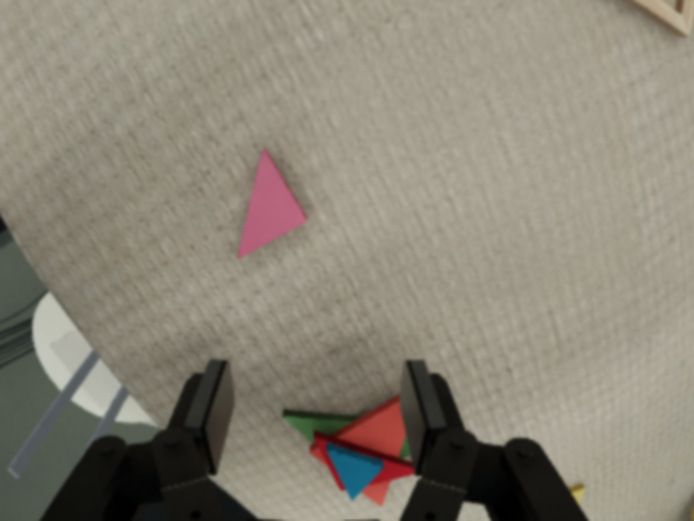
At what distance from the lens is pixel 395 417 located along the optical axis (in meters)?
0.22

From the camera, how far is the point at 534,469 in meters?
0.10

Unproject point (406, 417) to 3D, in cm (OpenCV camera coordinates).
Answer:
(2.1, 5.4, 14.4)

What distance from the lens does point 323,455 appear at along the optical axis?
0.22 m

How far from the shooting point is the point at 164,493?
8.4cm

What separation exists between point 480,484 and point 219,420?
0.08 metres

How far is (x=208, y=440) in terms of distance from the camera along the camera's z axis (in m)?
0.12

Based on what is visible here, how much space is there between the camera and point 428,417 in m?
0.12

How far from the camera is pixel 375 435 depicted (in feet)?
0.73

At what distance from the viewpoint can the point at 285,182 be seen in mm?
177

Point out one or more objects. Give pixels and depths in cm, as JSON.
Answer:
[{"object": "large red triangle", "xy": [386, 426], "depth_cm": 22.1}, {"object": "pink small triangle", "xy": [276, 202], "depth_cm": 17.8}]

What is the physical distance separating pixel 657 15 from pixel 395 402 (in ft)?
0.77

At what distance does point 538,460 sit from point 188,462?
93 millimetres

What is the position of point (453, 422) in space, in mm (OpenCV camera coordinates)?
(33, 49, 124)
